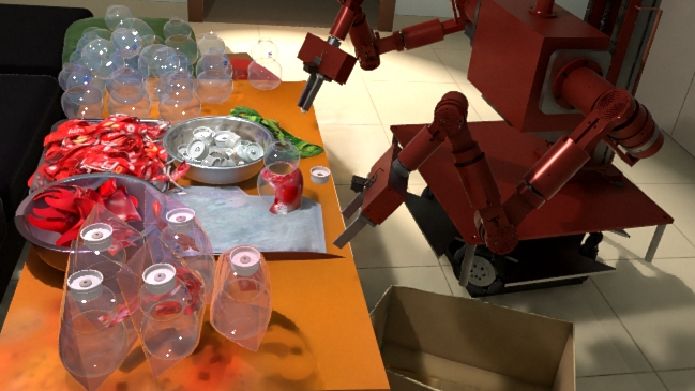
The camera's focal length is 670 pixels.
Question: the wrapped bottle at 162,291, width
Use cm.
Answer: Around 12 cm across.

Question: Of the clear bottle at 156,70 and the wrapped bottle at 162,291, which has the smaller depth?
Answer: The wrapped bottle.

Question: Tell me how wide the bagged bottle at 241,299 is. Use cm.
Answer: 10 cm

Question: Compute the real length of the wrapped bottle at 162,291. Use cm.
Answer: Roughly 19 cm at its longest.

